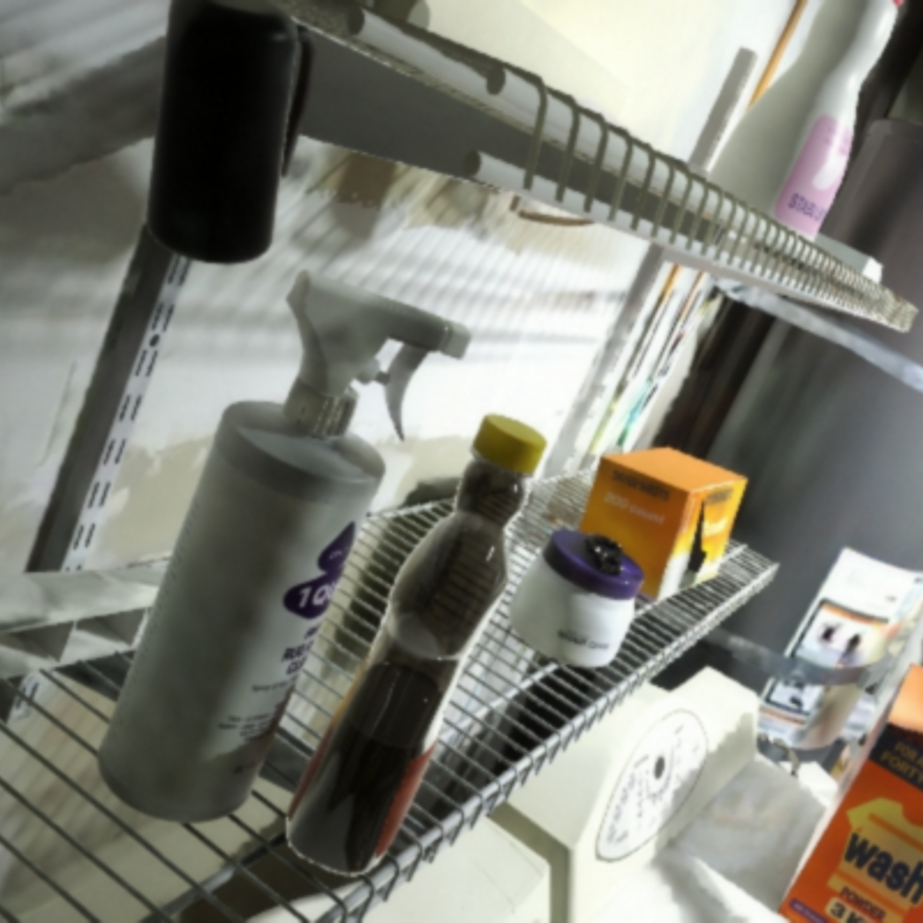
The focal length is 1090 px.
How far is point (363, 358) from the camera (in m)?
0.50
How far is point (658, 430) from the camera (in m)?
1.99
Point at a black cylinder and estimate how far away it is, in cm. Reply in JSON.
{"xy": [213, 137], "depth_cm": 33.7}
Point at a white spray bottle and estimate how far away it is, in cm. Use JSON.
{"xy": [236, 594], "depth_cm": 50.2}
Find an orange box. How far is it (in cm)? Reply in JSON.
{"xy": [656, 508], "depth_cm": 109.6}
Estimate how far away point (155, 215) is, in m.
0.35
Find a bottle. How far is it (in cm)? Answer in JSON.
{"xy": [365, 804], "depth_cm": 53.9}
